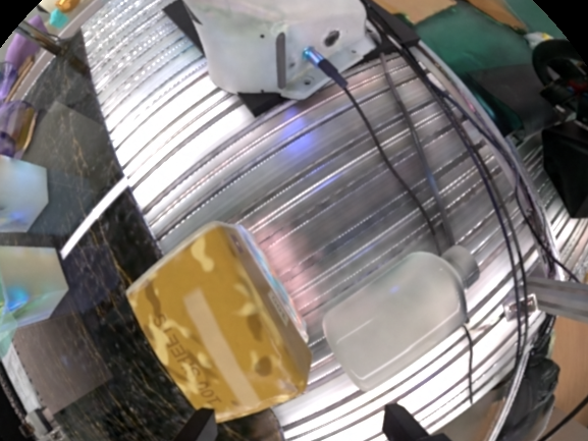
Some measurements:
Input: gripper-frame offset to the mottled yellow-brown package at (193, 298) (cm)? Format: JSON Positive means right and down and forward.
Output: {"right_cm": -6.1, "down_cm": -6.2, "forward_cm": 3.0}
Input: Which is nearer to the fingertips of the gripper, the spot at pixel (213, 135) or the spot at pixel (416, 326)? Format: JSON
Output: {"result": "spot at pixel (416, 326)"}
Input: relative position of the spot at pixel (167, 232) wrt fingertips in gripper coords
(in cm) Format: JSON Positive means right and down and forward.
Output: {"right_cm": -15.0, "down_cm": -12.9, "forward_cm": 16.0}
